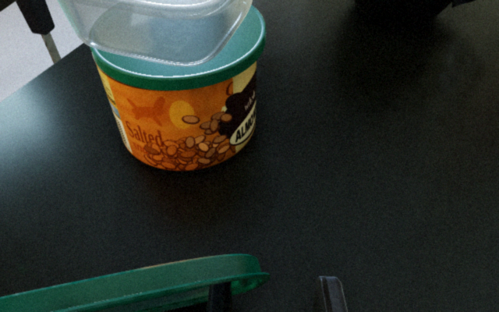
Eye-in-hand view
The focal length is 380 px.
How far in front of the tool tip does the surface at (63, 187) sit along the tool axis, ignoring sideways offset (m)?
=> 0.086 m.
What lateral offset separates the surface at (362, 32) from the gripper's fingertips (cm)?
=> Right by 8.6 cm.
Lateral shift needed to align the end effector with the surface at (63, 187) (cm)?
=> Left by 10.9 cm.
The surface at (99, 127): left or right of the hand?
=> Left.
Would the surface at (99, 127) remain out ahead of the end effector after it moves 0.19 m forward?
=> No.
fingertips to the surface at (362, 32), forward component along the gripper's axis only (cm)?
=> 24.5 cm.
